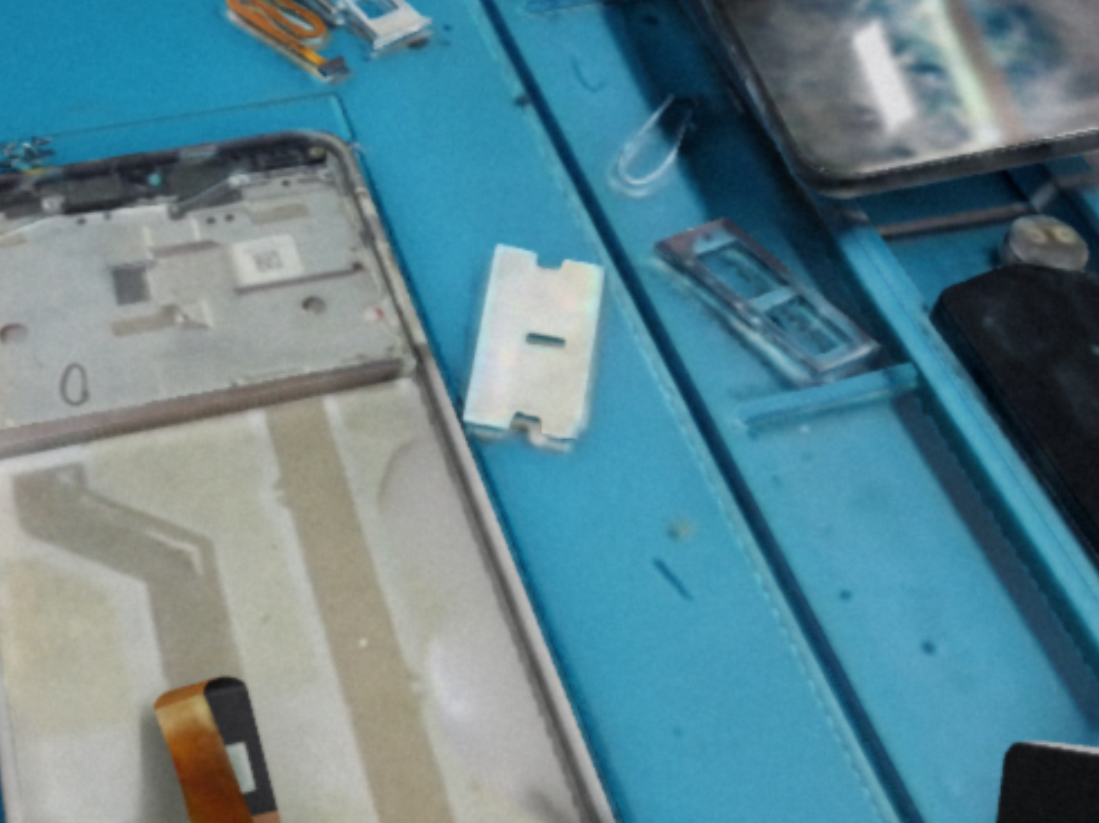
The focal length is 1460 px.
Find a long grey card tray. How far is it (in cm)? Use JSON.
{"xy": [692, 244], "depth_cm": 25.8}
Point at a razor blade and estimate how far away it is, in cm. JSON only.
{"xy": [545, 372], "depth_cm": 24.0}
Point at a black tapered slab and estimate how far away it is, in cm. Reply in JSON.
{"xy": [1064, 392], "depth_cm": 23.2}
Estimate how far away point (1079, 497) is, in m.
0.221
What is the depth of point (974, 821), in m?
0.199
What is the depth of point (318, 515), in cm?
22.0
